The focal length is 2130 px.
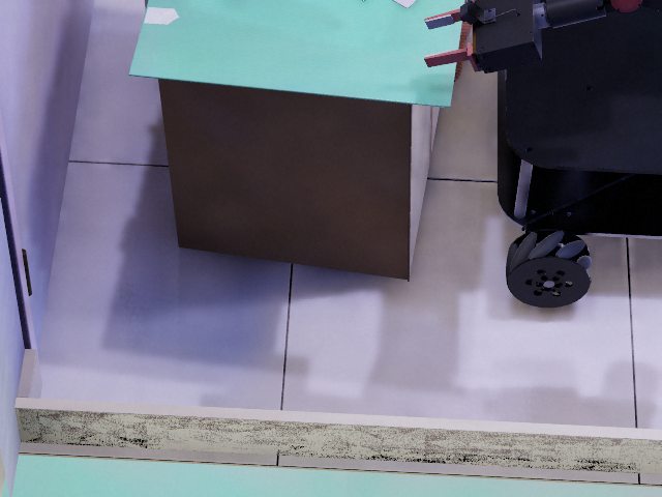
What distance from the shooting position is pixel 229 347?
3.713 meters

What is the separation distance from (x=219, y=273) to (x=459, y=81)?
65.4cm

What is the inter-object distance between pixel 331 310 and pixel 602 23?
702mm

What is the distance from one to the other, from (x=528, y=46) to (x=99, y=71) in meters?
1.277

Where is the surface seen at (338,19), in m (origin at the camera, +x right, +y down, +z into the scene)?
(0.012, -0.362, 3.359)

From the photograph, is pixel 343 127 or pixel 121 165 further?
pixel 121 165

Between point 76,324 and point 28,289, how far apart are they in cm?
25.0

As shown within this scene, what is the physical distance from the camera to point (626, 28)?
3.782 metres

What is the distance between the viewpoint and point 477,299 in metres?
3.788

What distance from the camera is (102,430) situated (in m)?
3.540

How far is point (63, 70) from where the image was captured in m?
3.834

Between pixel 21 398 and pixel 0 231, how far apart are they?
14.14 inches

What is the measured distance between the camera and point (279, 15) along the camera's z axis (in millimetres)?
3365

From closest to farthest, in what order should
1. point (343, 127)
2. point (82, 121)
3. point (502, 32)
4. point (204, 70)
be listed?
point (502, 32) → point (204, 70) → point (343, 127) → point (82, 121)

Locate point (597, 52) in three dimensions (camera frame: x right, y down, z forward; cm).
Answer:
(46.9, -34.5, 374.4)

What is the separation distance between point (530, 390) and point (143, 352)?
0.674 m

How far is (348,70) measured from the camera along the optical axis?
3.291 m

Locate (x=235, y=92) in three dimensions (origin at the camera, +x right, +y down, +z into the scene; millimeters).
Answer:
(-157, -255, 3487)

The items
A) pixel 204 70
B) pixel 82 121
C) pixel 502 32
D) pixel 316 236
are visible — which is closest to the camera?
pixel 502 32

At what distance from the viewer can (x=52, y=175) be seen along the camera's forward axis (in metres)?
3.756

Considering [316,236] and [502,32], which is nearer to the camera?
[502,32]

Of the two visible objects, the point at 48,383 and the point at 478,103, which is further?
the point at 478,103

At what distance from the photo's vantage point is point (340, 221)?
370.2 cm
